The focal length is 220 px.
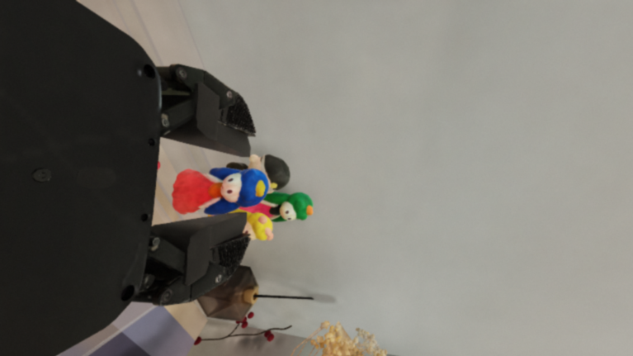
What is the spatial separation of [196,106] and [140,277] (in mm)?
78

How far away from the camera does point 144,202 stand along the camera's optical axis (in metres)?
0.068

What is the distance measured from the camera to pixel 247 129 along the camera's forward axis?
0.168 m

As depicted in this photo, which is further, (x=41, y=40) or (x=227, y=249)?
(x=227, y=249)

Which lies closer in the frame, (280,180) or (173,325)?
(280,180)

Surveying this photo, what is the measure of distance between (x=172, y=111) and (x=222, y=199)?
0.453 feet

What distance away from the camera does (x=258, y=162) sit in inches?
9.41

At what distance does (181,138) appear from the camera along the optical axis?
0.122m

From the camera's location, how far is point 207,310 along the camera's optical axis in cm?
39.5

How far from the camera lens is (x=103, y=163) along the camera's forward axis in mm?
56

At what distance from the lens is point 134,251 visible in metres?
0.065

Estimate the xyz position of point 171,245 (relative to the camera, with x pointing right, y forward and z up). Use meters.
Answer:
(-0.067, 0.097, -0.030)

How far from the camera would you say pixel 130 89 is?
0.062 m

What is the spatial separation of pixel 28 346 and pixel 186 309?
0.404 m

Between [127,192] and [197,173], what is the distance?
184 mm

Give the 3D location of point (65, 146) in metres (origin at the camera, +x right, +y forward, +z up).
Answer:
(-0.057, 0.048, 0.007)

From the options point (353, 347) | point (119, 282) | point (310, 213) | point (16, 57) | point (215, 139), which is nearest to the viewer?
point (16, 57)
